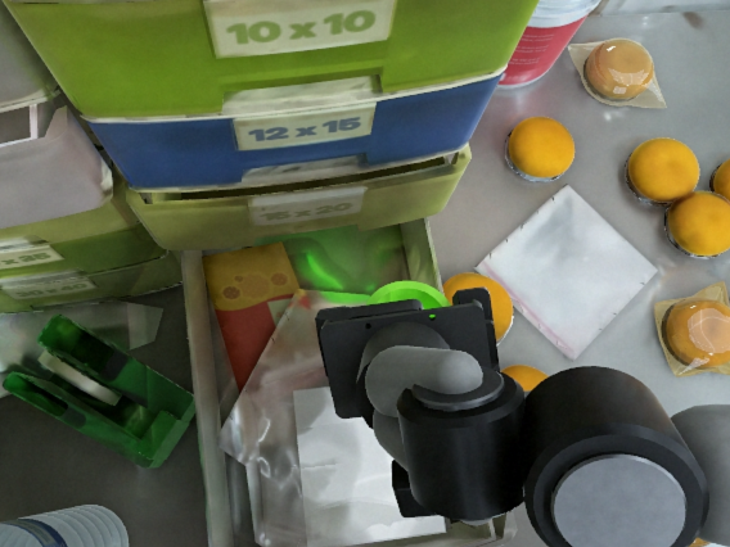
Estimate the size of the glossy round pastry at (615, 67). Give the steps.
Real size ≈ 8.8 cm
Edge pixels: (612, 38), (621, 106)
Apparent size = √((621 − 612)² + (106 − 38)²) = 69 px
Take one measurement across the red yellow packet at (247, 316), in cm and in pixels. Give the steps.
Real size ≈ 6.8 cm
Edge pixels: (220, 325), (287, 305)
Apparent size = √((287 − 220)² + (325 − 305)²) = 70 px
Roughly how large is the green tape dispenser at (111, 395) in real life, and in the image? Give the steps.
Real size ≈ 16.1 cm
Edge pixels: (39, 355), (181, 435)
Apparent size = √((181 − 39)² + (435 − 355)²) = 163 px
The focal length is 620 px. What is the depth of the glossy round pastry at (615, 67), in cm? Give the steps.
Depth = focal length × real size ÷ apparent size = 620 × 8.8 ÷ 69 = 79.1 cm
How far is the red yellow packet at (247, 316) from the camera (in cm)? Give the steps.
Depth = focal length × real size ÷ apparent size = 620 × 6.8 ÷ 70 = 60.2 cm
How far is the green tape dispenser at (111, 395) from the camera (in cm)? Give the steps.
Depth = focal length × real size ÷ apparent size = 620 × 16.1 ÷ 163 = 61.2 cm
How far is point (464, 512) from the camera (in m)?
0.267
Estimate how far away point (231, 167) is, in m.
0.416
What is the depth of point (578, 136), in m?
0.806
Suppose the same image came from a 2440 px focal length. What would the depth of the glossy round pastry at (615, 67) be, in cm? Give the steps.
Depth = focal length × real size ÷ apparent size = 2440 × 8.8 ÷ 69 = 311.2 cm
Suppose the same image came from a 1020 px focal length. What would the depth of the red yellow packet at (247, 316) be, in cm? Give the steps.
Depth = focal length × real size ÷ apparent size = 1020 × 6.8 ÷ 70 = 99.1 cm
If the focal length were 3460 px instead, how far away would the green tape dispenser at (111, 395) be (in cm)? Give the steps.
Depth = focal length × real size ÷ apparent size = 3460 × 16.1 ÷ 163 = 341.8 cm
